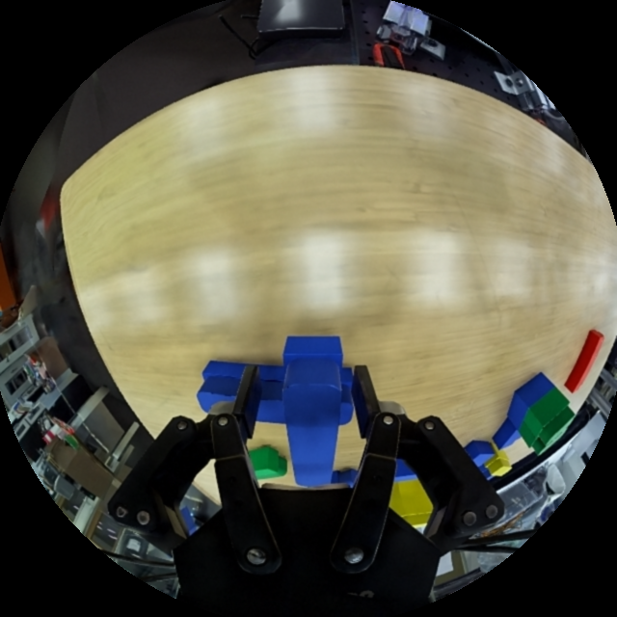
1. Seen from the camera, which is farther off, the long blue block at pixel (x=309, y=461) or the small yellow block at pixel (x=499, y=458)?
the small yellow block
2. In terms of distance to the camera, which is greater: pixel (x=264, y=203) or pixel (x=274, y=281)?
pixel (x=274, y=281)
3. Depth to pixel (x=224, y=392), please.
about 149 mm
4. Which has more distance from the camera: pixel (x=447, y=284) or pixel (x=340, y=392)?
pixel (x=447, y=284)
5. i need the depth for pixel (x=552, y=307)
about 148 mm
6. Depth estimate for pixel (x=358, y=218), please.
about 134 mm
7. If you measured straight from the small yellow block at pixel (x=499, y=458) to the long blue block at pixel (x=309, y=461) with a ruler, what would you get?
about 387 mm
